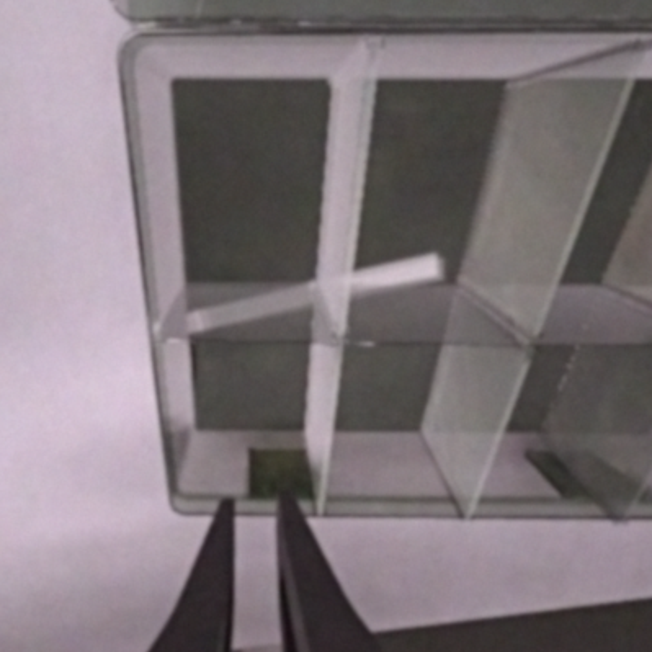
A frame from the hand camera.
How far back from the lens is the spot at 343,600? 5.9 cm
What's the camera's distance to the spot at 291,631? 7.5 cm
What distance is the spot at 294,580 from the camera at? 6.2 cm
Checking: how far is the spot at 294,580 from the spot at 190,579? 1.8 cm
does the spot at 304,595 sit further than 4 cm away from the lens
Reply YES or NO. YES
Does the gap between the lens and the spot at 304,572 exceed 9.4 cm? Reply YES or NO. NO
